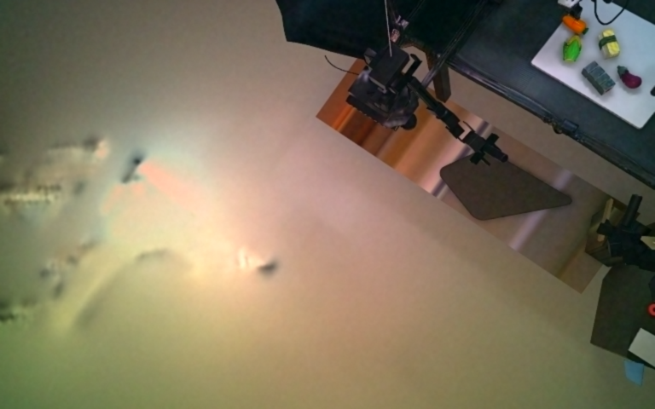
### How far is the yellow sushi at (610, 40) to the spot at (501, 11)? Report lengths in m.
0.33 meters

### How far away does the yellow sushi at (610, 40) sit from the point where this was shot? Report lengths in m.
1.53 meters

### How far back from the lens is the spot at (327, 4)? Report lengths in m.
1.49 meters

